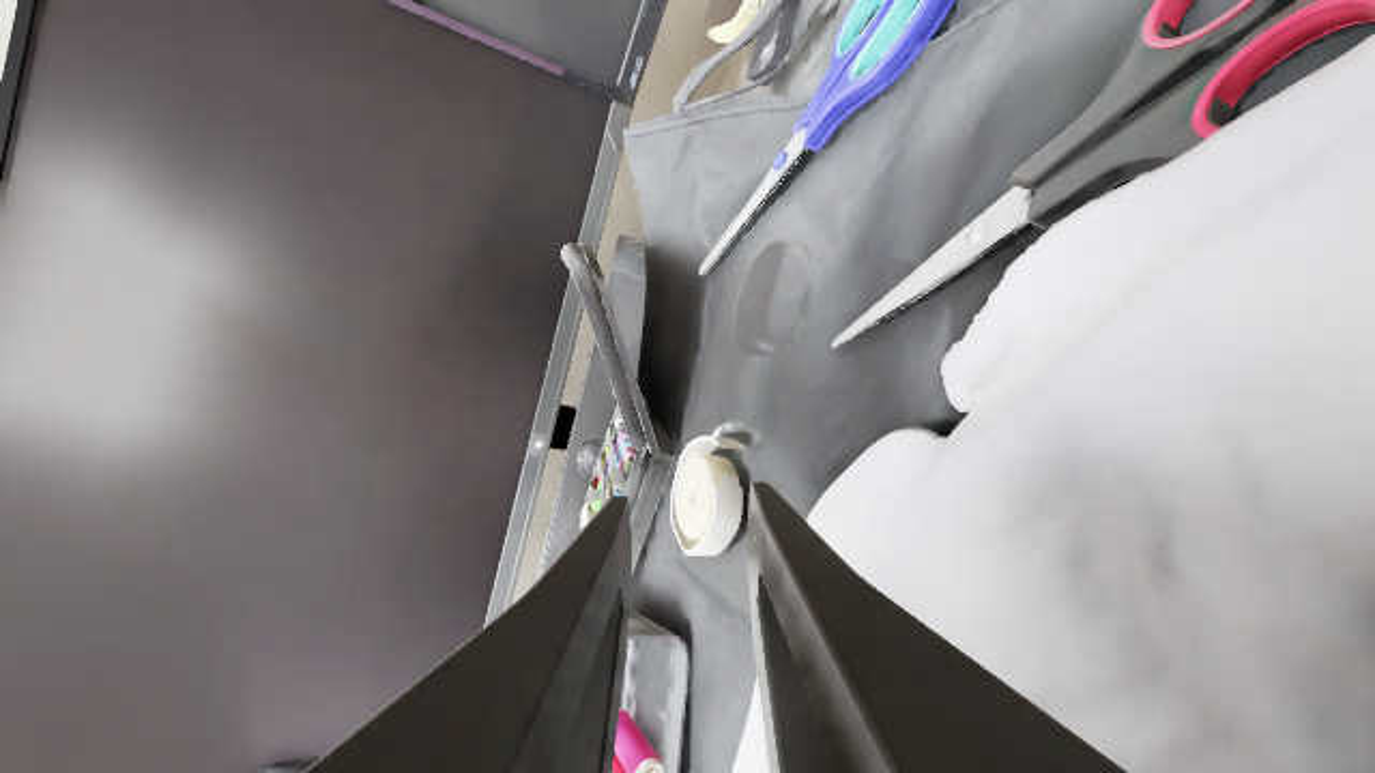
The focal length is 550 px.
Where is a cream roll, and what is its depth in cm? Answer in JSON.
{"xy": [705, 482], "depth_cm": 28.7}
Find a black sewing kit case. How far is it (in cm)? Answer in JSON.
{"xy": [652, 451], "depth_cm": 35.6}
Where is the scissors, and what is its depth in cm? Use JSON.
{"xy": [1139, 134], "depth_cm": 14.6}
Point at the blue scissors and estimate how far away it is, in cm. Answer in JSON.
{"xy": [856, 78], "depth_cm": 27.4}
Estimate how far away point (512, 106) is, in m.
0.460
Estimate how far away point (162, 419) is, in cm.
40.4
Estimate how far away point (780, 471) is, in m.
0.276
